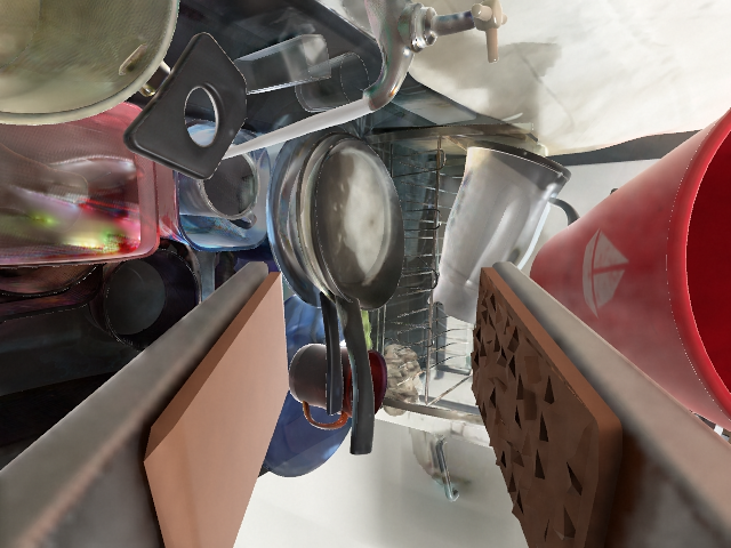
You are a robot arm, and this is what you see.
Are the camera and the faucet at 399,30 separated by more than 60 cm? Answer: no
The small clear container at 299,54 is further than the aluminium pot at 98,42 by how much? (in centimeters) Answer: approximately 20.8 cm
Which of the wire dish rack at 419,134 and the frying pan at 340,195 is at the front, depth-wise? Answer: the frying pan
